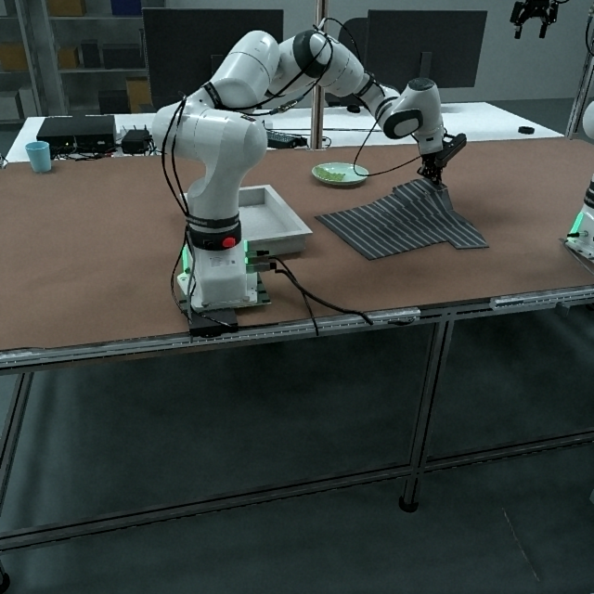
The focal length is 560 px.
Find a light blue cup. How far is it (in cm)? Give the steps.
Location: (38, 151)
Edges: (36, 141), (39, 172)
Span in the image = √((39 - 36)² + (172 - 141)²) = 31 px
Actual span ≈ 11.2 cm
Depth = focal length × actual span / span in the image = 560 × 11.2 / 31 = 202.3 cm
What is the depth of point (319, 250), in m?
1.517
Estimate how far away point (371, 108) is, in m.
1.636
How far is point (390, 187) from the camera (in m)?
1.940
